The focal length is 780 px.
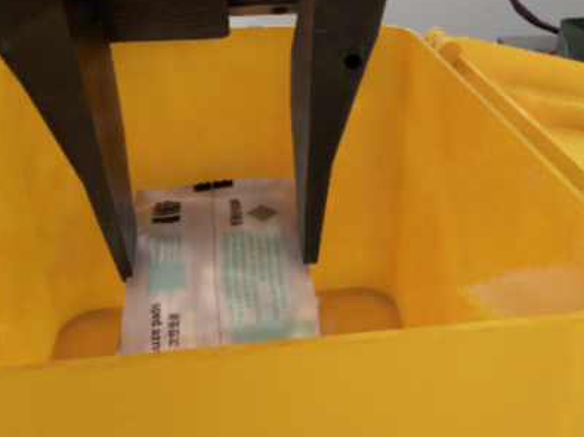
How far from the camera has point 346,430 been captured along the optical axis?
0.12 m

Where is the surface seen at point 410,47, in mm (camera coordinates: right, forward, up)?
(46, 297, 66)

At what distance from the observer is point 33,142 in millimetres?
310

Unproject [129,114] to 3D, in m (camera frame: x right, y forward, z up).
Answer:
(-0.064, 0.317, 0.042)

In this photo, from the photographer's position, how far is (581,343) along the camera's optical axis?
0.12 m

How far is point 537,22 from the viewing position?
69.1 centimetres

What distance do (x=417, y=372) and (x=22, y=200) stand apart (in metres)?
0.22

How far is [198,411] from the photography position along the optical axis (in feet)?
0.39

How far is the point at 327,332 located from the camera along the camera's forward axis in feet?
1.09

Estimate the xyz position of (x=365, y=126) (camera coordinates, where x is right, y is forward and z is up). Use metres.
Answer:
(0.032, 0.326, 0.039)

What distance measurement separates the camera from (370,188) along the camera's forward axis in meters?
0.34

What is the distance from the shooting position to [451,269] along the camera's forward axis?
10.03 inches

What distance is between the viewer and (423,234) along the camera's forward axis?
0.953 ft
